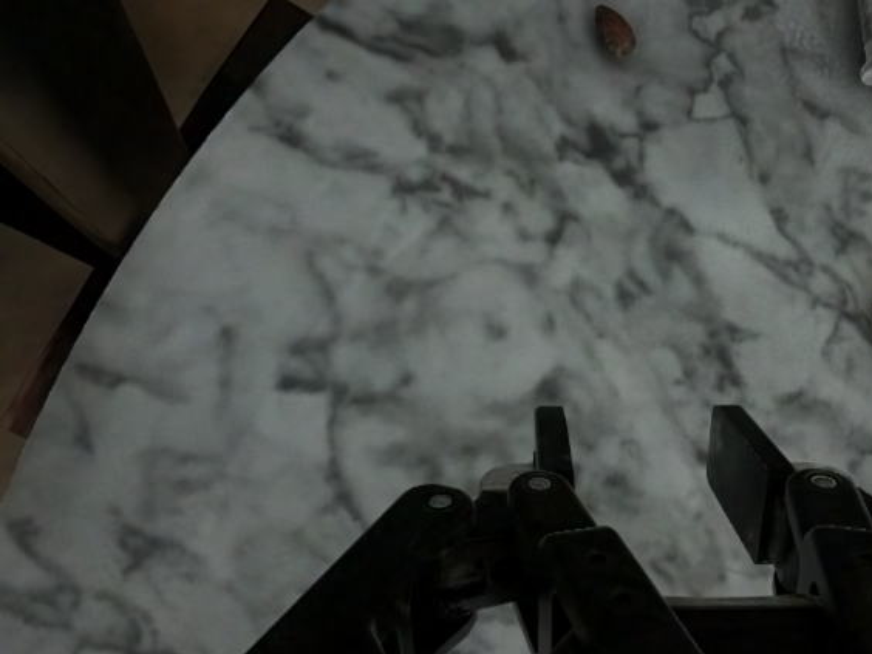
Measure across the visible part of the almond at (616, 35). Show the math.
True size ≈ 2.1 cm
Edges: (595, 14), (633, 52)
Size in pixels = sqrt((633 - 595)^2 + (52 - 14)^2) = 54 px
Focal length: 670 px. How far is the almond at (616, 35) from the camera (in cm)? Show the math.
Distance = focal length * true size / size in pixels = 670 * 2.1 / 54 = 26.1 cm
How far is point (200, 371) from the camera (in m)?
0.220
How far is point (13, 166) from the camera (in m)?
0.501
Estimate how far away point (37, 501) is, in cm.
20.7
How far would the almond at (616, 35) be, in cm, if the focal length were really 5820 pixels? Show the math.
Distance = focal length * true size / size in pixels = 5820 * 2.1 / 54 = 226.3 cm
